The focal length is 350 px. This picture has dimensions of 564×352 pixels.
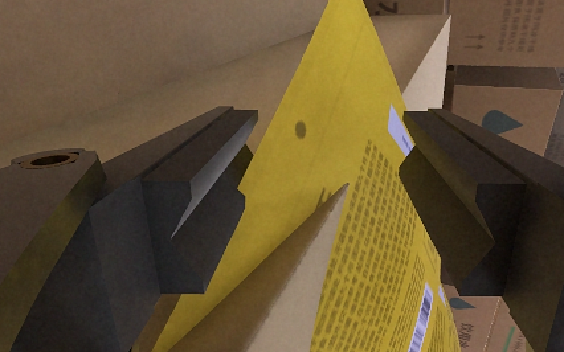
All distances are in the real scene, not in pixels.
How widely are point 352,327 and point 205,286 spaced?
0.272 feet

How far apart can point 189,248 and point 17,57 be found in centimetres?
19.4

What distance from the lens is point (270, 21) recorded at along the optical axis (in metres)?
0.40

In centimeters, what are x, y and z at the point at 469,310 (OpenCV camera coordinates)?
(67.2, 47.8, 119.7)

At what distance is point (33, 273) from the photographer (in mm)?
30

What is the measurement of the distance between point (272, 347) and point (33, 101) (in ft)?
0.64

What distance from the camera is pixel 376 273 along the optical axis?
0.14 meters

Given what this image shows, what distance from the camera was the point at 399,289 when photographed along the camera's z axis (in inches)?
5.92

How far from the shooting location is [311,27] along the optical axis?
1.632 feet

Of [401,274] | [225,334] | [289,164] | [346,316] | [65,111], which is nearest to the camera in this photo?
[225,334]

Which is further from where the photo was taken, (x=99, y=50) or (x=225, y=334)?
(x=99, y=50)

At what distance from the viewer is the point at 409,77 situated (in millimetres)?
241

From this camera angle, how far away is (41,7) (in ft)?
0.67

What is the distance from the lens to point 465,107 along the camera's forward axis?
0.75 m

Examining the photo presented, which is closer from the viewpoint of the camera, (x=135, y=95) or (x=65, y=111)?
(x=65, y=111)

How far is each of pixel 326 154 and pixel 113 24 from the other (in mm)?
194

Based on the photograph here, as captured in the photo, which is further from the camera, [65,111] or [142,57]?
[142,57]

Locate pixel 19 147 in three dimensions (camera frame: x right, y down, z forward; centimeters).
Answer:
(-12.9, -1.5, 19.4)

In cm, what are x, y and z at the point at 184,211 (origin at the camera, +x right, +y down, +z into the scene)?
(-1.5, 0.5, 5.8)

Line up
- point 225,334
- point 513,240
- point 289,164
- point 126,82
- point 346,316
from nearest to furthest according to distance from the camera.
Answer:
point 513,240 < point 225,334 < point 289,164 < point 346,316 < point 126,82

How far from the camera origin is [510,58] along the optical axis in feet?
2.12

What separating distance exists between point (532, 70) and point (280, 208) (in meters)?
0.88

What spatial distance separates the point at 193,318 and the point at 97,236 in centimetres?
4.3
